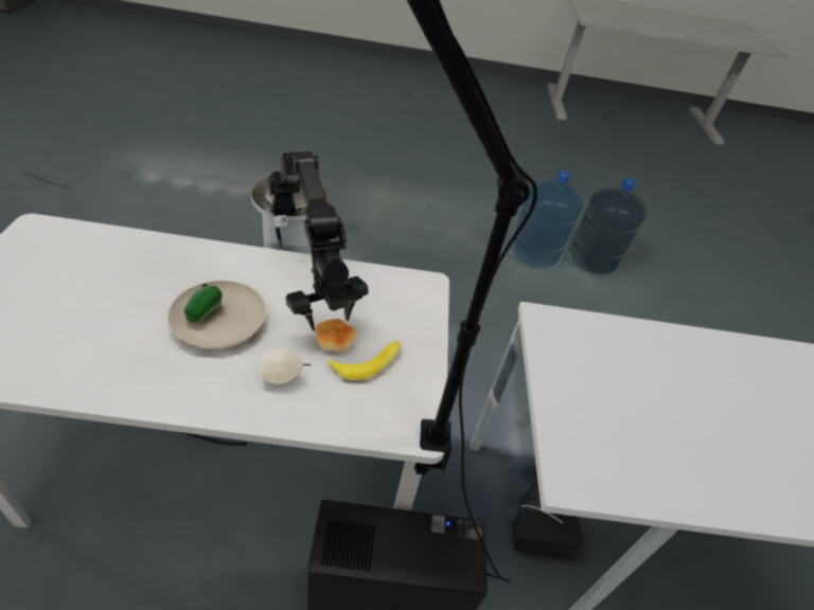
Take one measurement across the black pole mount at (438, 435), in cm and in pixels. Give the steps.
Physical size ~ 6.6 cm
Endpoints: (419, 434), (451, 437)
Apparent size = sqrt((451 - 419)**2 + (437 - 434)**2) = 32 px
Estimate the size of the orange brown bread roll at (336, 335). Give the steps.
Physical size ~ 9.7 cm
Endpoints: (315, 335), (357, 335)
Apparent size = 357 - 315 = 42 px
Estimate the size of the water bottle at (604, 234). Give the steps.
Physical size ~ 51.7 cm
Endpoints: (586, 271), (632, 179)
Apparent size = sqrt((632 - 586)**2 + (271 - 179)**2) = 103 px
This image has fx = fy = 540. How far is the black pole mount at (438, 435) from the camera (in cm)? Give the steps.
Depth = focal length * physical size / apparent size = 540 * 6.6 / 32 = 111.4 cm
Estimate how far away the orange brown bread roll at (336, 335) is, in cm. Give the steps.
Depth = focal length * physical size / apparent size = 540 * 9.7 / 42 = 124.7 cm
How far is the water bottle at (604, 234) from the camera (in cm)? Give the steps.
Depth = focal length * physical size / apparent size = 540 * 51.7 / 103 = 271.0 cm
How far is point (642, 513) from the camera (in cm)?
109.0
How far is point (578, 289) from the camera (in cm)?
278.8
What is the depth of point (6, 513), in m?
1.560
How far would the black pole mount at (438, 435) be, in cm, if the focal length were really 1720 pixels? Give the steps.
Depth = focal length * physical size / apparent size = 1720 * 6.6 / 32 = 354.8 cm
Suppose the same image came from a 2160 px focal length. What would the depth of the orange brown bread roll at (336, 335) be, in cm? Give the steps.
Depth = focal length * physical size / apparent size = 2160 * 9.7 / 42 = 498.9 cm
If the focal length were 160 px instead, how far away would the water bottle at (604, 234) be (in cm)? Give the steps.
Depth = focal length * physical size / apparent size = 160 * 51.7 / 103 = 80.3 cm
